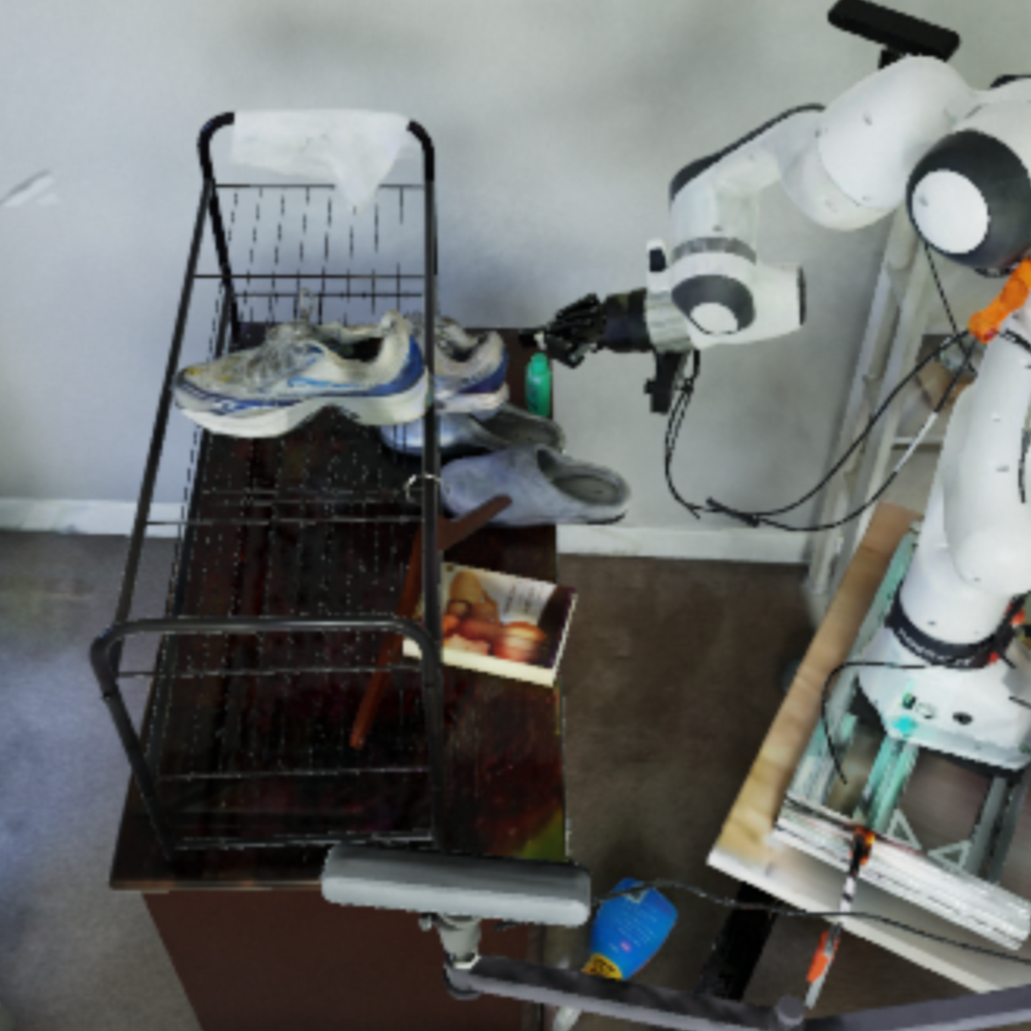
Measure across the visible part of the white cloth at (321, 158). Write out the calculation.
Physical size ~ 20.5 cm
Opposite edges: (231, 149), (392, 165)
Size in pixels = sqrt((392 - 231)**2 + (165 - 149)**2) = 162 px
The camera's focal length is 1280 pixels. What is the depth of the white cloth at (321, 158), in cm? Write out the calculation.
Depth = focal length * physical size / size in pixels = 1280 * 20.5 / 162 = 162.0 cm
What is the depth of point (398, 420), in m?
1.37
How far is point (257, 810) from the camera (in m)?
1.41
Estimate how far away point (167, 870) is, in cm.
136.3
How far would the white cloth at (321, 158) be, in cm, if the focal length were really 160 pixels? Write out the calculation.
Depth = focal length * physical size / size in pixels = 160 * 20.5 / 162 = 20.2 cm
